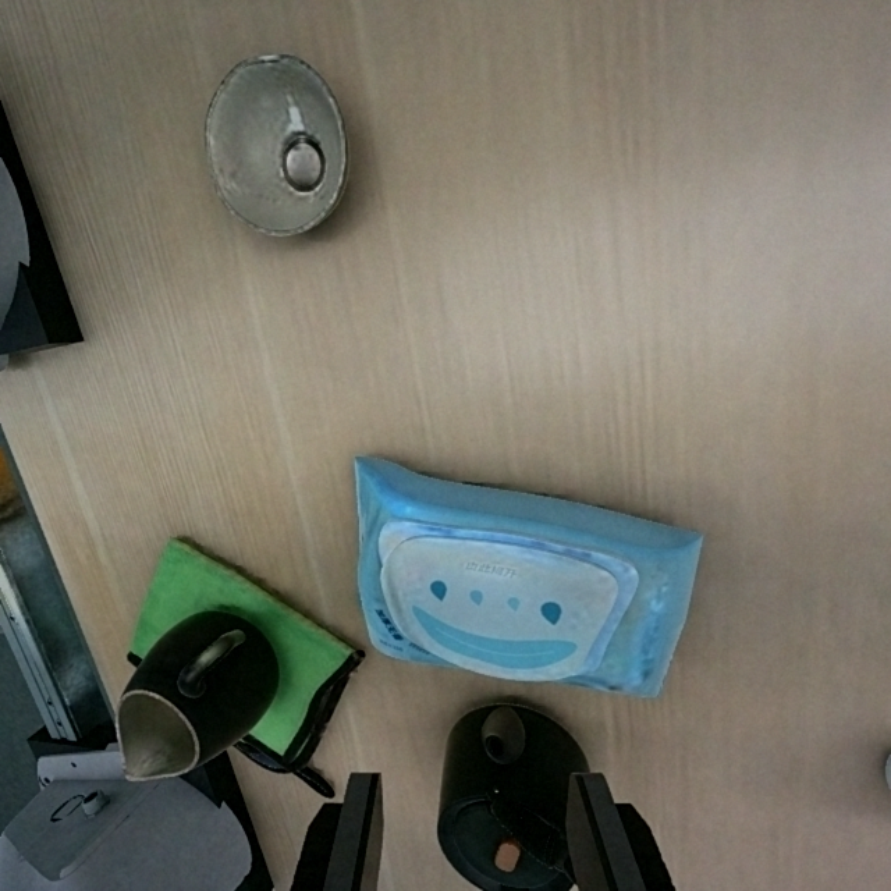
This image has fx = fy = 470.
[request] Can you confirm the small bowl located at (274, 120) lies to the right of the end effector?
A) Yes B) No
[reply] B)
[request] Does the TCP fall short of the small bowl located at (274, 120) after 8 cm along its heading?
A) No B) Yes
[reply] B)
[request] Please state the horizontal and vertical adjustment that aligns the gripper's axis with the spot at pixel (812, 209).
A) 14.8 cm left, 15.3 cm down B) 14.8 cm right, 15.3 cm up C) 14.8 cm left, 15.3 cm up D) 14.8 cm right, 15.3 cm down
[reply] B)
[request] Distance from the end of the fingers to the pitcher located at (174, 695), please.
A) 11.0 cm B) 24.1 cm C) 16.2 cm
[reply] B)
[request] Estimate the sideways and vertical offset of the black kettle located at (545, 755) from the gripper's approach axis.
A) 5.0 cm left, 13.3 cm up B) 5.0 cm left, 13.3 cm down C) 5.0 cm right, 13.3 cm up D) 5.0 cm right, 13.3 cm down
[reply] D)
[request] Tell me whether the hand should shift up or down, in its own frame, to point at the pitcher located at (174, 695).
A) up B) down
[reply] B)
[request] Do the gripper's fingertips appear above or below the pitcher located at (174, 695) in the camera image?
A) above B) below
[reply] B)
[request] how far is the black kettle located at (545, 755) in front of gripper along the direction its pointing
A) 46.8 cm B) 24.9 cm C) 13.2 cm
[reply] C)
